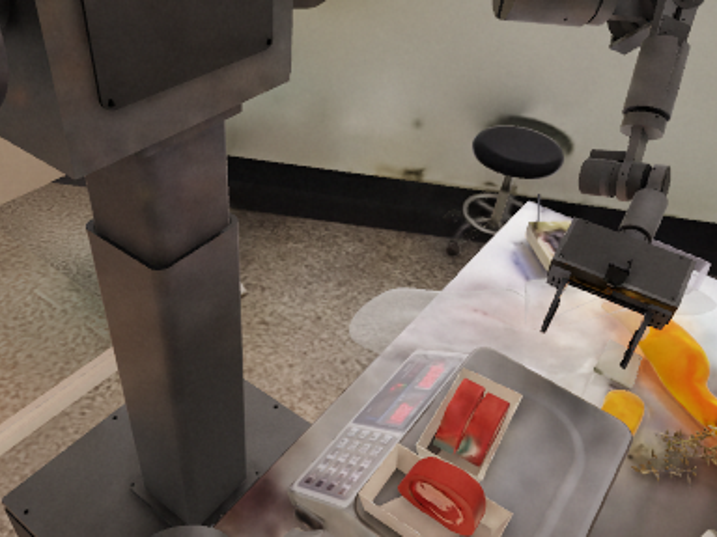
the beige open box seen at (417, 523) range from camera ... 70.5 cm
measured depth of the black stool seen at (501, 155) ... 227.6 cm
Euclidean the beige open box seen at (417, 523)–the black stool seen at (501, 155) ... 176.7 cm
